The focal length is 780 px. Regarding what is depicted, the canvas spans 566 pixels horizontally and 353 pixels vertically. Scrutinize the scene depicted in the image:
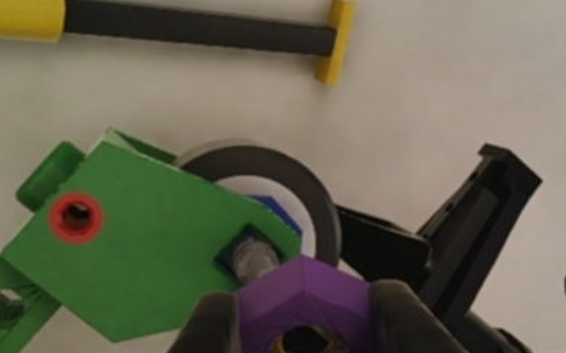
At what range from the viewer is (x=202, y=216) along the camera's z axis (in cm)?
19.8

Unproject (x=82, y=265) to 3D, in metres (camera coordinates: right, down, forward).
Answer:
(-0.050, 0.022, 0.195)

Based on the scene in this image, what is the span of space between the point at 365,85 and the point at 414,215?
78 mm

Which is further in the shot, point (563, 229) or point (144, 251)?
point (563, 229)

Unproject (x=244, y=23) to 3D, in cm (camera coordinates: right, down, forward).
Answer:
(-1.3, -5.2, 26.9)

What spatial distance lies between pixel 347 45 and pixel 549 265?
0.684ft

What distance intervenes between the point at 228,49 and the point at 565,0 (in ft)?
0.555

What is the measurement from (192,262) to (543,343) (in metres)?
0.335

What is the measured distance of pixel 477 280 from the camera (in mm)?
270

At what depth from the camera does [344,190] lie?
33.8 centimetres

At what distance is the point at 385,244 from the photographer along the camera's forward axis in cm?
26.1

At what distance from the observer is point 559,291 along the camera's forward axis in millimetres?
453

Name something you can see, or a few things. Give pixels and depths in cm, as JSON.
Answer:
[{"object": "yellow gray rod", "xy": [10, 6], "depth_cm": 22.4}, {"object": "green angular bracket", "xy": [150, 268], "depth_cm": 19.8}]

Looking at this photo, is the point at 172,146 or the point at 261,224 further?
the point at 172,146

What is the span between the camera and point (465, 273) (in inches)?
10.63

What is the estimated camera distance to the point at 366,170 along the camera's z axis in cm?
33.9

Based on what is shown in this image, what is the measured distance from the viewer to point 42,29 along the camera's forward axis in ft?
0.758
